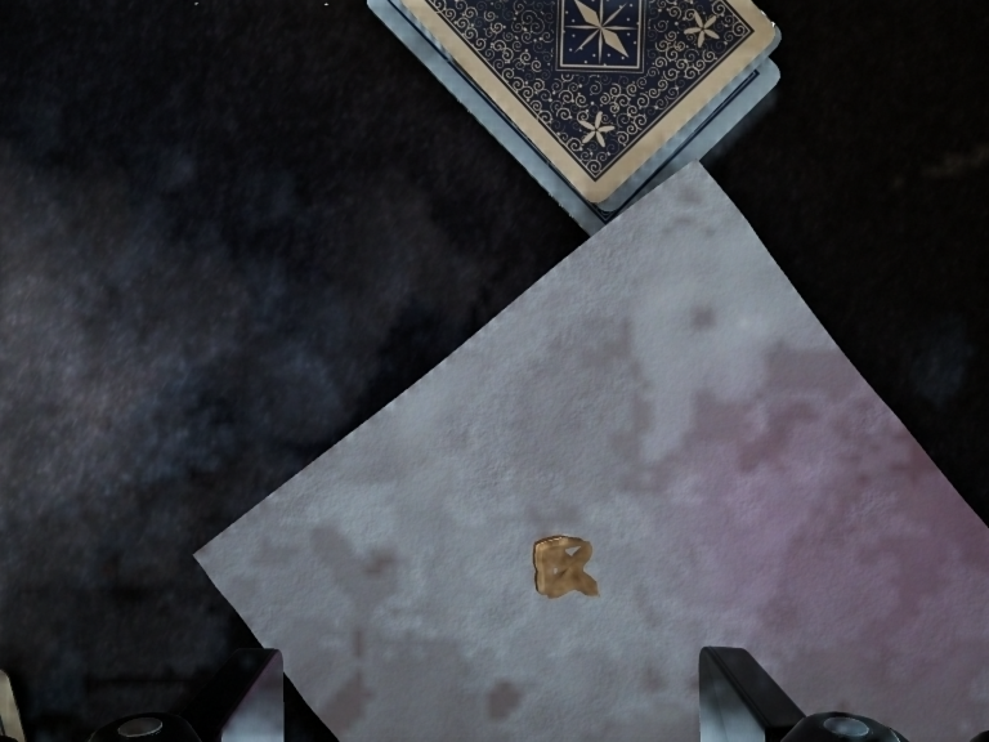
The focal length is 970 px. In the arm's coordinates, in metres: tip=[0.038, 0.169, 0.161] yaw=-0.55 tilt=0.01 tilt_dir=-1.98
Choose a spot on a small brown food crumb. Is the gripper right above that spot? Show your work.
Small brown food crumb: pixel (546, 585)
Going straight down, the gripper lands at: (492, 575)
Error right in the image: about 0.014 m
Error up in the image: about -0.002 m
Image right, in the arm's axes = (cos(yaw), sin(yaw)) = (cos(-0.55), sin(-0.55)) = (0.853, -0.523)
Image up, in the arm's axes = (-sin(yaw), cos(yaw)) = (0.523, 0.853)
Move = error right * image right + error up * image up = 0.014 * (0.853, -0.523) + (-0.002) * (0.523, 0.853) = (0.011, -0.009) m
New position = tip + move = (0.038, 0.169) + (0.011, -0.009) = (0.049, 0.160) m
Distance to move = sqrt(0.011^2 + (-0.009)^2) = 0.014 m
Lined up (within 0.02 m)? 0.014 < 0.02, so yes
